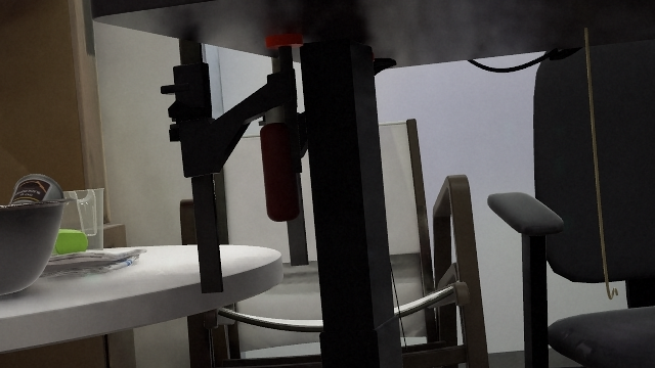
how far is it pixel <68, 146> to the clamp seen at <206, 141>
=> 4.0 ft
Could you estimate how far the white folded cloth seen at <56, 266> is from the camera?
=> 3.8 ft
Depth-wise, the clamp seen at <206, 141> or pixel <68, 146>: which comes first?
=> The clamp seen at <206, 141>
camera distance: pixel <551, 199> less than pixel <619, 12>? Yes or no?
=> No
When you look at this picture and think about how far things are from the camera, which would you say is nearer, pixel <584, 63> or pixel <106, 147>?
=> Pixel <584, 63>
